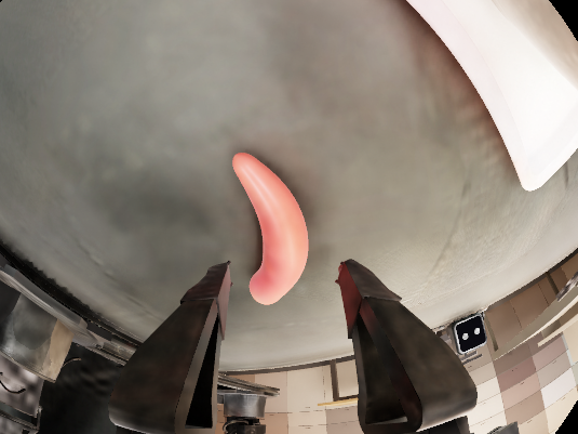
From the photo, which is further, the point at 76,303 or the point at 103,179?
the point at 76,303

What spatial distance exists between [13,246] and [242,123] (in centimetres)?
26.0

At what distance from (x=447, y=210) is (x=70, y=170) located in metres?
0.202

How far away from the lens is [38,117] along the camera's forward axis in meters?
0.063

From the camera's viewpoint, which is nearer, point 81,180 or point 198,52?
point 198,52

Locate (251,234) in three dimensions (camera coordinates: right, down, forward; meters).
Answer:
(-0.019, 0.009, 0.121)

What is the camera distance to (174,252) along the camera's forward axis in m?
0.129

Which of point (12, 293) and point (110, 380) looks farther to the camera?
point (110, 380)

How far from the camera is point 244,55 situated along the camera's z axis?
6.5 centimetres

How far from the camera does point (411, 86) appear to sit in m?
0.073

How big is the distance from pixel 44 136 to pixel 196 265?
116 mm

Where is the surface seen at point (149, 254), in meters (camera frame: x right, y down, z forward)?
(-0.085, 0.023, 0.130)

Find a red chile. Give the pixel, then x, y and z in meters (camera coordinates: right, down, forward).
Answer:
[276, 276], at (-0.006, 0.029, 0.114)

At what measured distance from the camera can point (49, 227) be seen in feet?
0.362

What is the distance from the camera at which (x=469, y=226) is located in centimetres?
12.6

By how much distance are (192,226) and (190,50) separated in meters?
0.082

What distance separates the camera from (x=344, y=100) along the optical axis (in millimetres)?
78

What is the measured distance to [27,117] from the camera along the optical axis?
0.198 ft
